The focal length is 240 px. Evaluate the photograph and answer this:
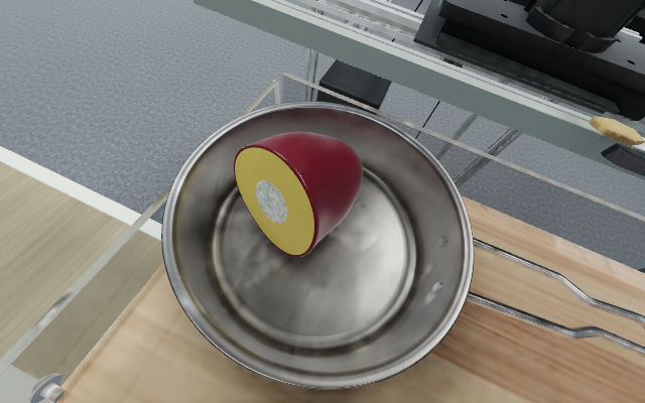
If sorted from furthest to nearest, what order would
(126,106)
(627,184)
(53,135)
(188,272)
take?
(627,184) → (126,106) → (53,135) → (188,272)

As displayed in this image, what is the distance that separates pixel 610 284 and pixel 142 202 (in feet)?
2.989

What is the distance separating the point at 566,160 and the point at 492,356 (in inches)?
60.95

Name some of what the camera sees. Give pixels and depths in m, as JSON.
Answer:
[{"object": "dark red vegetable", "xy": [291, 176], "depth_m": 0.067}, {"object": "silver metal pot", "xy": [409, 298], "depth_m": 0.090}]

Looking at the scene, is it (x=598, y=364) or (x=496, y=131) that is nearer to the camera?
(x=598, y=364)

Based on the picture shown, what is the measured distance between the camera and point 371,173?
0.394ft

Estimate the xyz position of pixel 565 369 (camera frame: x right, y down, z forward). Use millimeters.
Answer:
(94, 65, 91)

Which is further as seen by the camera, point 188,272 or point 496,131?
point 496,131

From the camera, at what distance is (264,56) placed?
1.178 m

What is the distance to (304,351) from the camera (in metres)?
0.078

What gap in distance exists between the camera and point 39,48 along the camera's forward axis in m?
0.967

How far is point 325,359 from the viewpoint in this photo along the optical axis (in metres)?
0.073

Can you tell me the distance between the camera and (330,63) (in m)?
1.235

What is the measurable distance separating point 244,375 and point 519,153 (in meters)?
1.430

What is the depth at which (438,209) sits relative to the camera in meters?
0.093

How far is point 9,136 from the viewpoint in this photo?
75.4 centimetres

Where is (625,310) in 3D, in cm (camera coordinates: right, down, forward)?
(9.9, 3.6, 7.7)

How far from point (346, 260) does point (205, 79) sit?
1207mm
